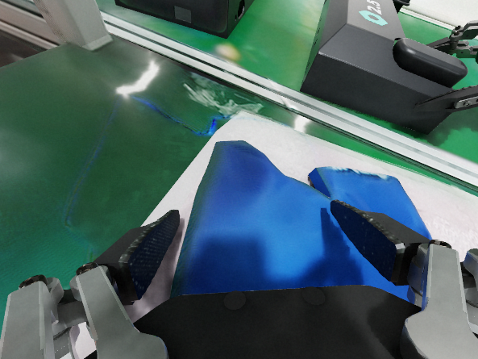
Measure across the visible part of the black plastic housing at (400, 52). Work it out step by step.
True size ≈ 21.7 cm
Opposite edges: (317, 24), (466, 74)
Size in pixels = √((466 − 317)² + (74 − 24)²) = 157 px
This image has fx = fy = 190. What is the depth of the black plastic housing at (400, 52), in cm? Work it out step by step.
Depth = focal length × true size ÷ size in pixels = 190 × 21.7 ÷ 157 = 26.3 cm
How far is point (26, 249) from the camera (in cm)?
12.7
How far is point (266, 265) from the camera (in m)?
0.113
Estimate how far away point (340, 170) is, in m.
0.175
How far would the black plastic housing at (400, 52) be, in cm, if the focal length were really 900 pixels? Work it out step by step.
Depth = focal length × true size ÷ size in pixels = 900 × 21.7 ÷ 157 = 124.4 cm
